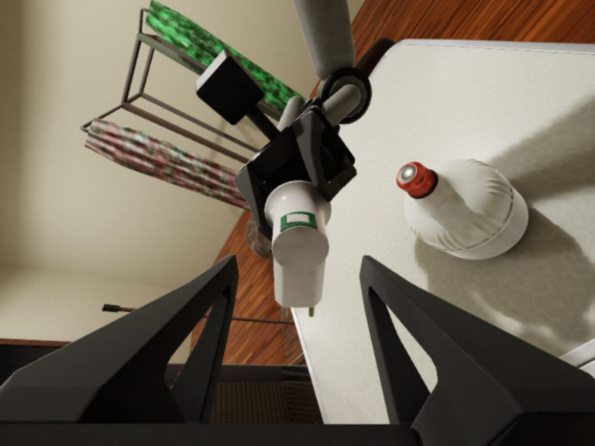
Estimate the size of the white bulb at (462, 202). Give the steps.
Real size: about 10.9 cm
Endpoints: (459, 158), (466, 258)
Size in the image = sqrt((466 - 459)^2 + (258 - 158)^2) = 100 px
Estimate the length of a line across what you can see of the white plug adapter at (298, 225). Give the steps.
Real size: about 8.3 cm
Endpoints: (298, 180), (298, 307)
Size in the image = 307 - 180 = 127 px
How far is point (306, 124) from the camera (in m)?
0.184
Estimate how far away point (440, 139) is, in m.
0.385
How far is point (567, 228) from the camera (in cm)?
24.0
